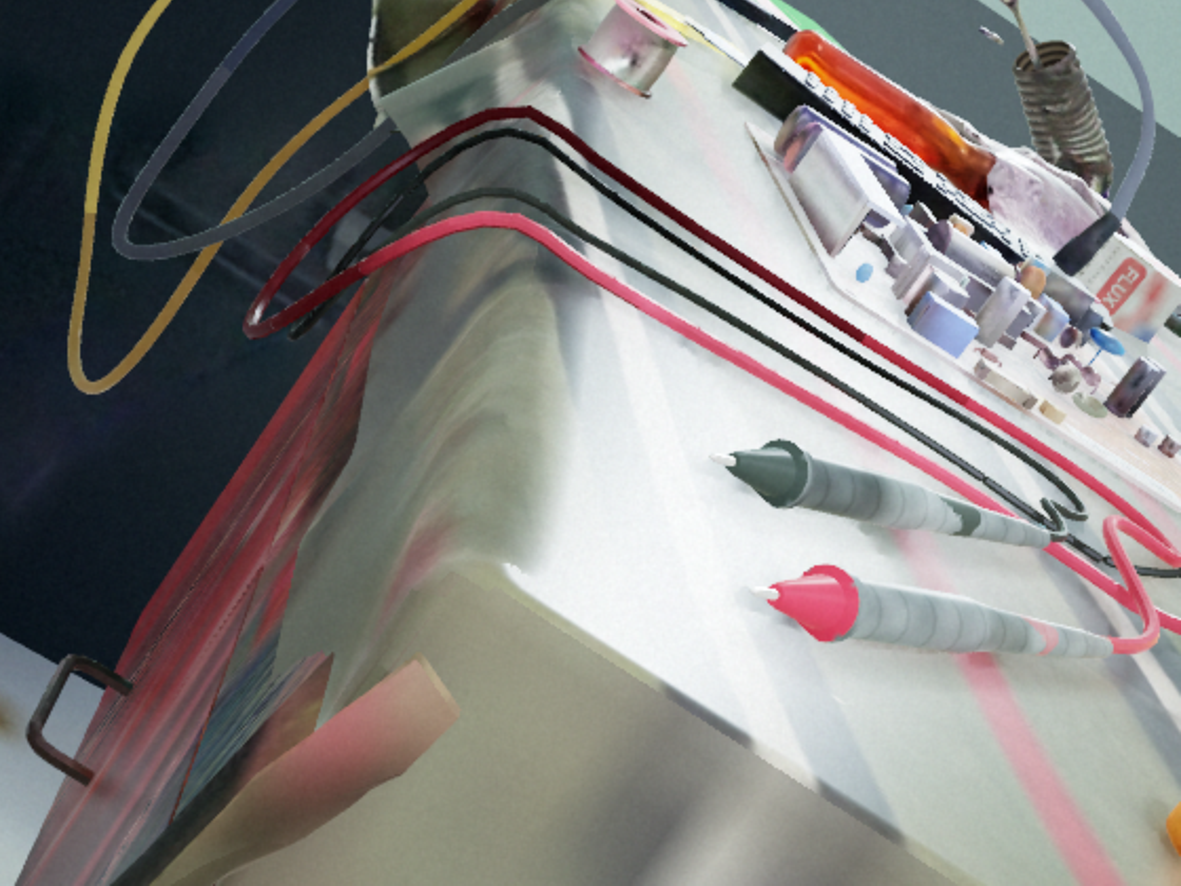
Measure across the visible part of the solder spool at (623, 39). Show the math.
True span ~ 2.6 cm
Edge pixels: (599, 23), (665, 69)
Span in the image = sqrt((665 - 599)**2 + (69 - 23)**2) = 80 px
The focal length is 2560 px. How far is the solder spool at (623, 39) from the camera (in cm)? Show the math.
Distance = focal length * true span / span in the image = 2560 * 2.6 / 80 = 83.2 cm
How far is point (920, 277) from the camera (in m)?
0.784
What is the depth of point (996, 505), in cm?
60.8
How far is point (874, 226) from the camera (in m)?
0.879
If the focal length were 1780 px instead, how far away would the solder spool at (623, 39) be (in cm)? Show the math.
Distance = focal length * true span / span in the image = 1780 * 2.6 / 80 = 57.9 cm
